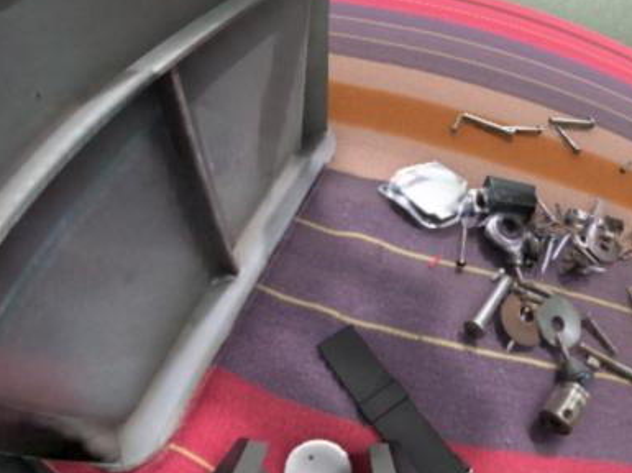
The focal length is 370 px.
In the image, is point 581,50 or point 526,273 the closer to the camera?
point 526,273

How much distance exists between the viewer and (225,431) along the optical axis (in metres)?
0.143

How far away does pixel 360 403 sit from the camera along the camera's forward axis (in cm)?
14.5

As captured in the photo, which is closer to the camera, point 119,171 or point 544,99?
point 119,171

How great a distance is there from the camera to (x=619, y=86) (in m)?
0.288

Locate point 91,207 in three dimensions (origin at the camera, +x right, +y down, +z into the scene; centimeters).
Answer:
(-5.7, -0.7, 8.2)

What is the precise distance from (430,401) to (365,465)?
40mm

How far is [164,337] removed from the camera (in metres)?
0.148

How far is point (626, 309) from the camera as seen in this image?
6.27 inches

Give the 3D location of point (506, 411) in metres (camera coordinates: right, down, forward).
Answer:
(0.085, 0.081, 0.140)

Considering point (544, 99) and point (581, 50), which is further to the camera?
point (581, 50)

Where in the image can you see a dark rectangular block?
(504, 194)

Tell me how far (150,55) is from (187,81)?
22 mm

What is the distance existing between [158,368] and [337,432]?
8.3 centimetres

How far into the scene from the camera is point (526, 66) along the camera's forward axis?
0.296 metres

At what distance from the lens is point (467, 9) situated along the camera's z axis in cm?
37.2

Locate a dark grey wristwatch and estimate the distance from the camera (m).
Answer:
(439,460), 0.129 m

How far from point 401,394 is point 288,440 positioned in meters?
0.052

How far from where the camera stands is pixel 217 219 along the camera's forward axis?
137 mm

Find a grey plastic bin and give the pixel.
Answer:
(110, 204)
